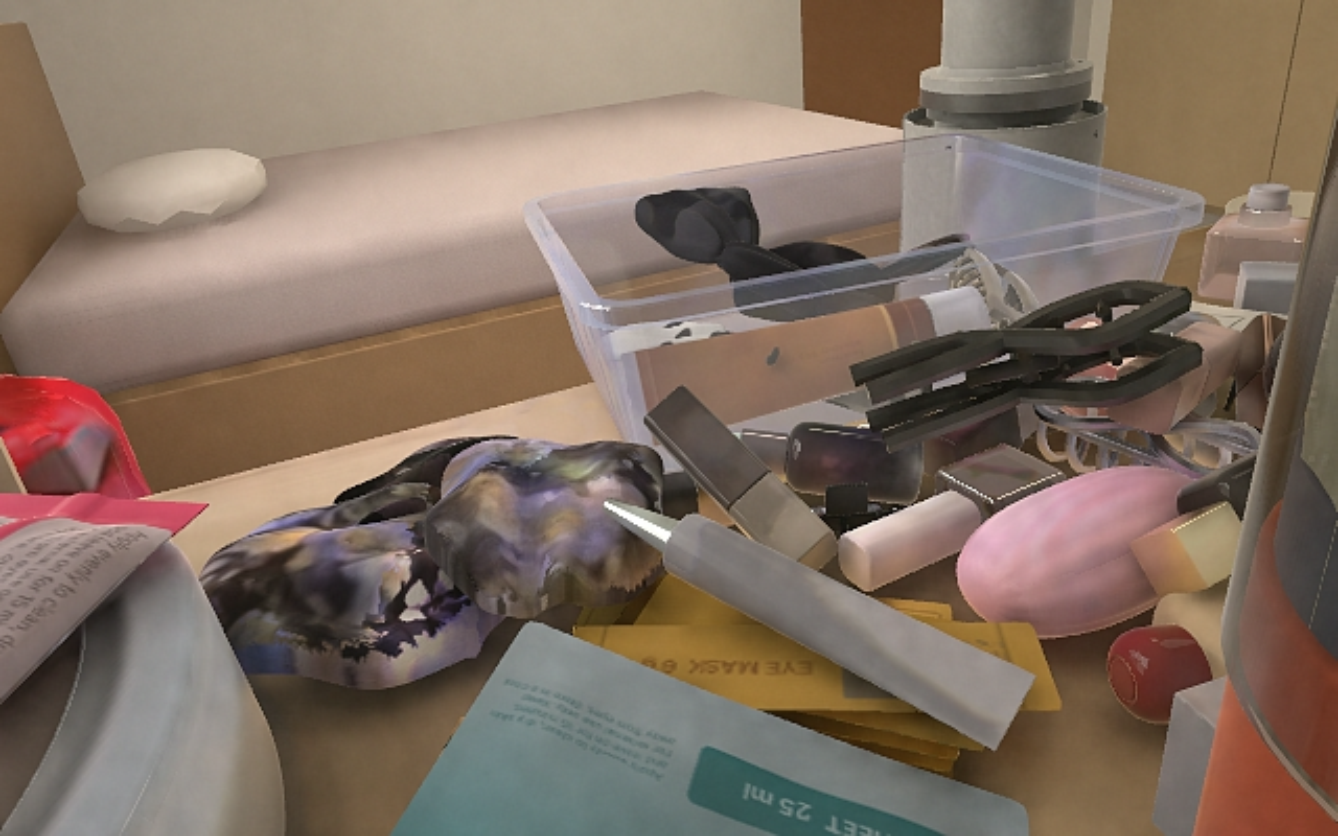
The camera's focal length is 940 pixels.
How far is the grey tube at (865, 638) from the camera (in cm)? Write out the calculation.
Physical size ~ 12.1 cm
Opposite edges: (602, 507), (1015, 713)
Size in pixels = sqrt((1015 - 602)**2 + (713 - 507)**2) = 462 px
Distance = focal length * physical size / size in pixels = 940 * 12.1 / 462 = 24.6 cm
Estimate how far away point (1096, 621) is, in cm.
24.7
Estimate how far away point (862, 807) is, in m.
0.202
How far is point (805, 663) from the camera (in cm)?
23.5
